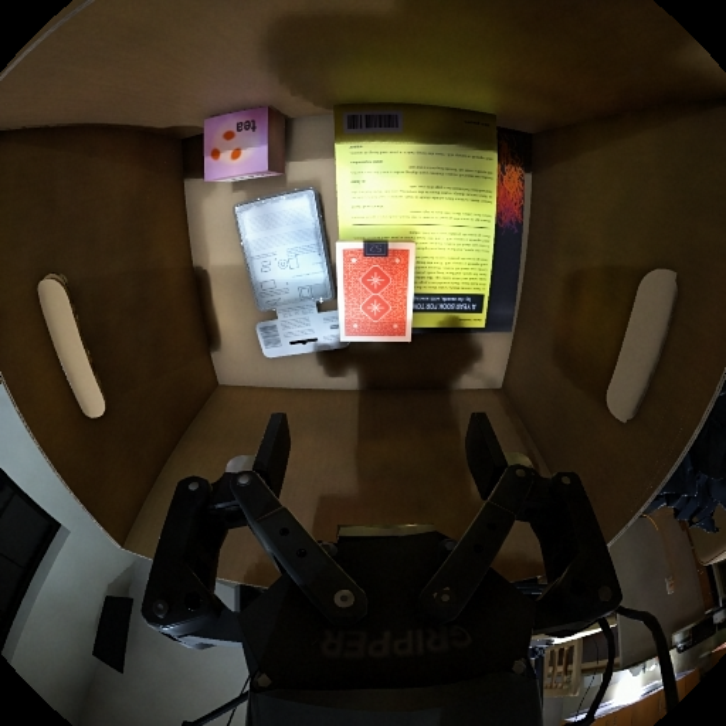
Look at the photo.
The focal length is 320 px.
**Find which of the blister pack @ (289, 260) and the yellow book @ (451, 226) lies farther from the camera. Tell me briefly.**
My answer is the blister pack.

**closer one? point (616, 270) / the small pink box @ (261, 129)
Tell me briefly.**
Point (616, 270) is closest.

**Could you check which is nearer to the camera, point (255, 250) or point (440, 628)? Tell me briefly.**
Point (440, 628) is closest.

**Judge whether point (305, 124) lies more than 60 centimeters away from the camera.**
nope

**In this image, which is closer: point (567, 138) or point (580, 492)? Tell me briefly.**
Going with point (580, 492).

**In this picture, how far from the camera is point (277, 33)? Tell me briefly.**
That's 8.7 centimeters.

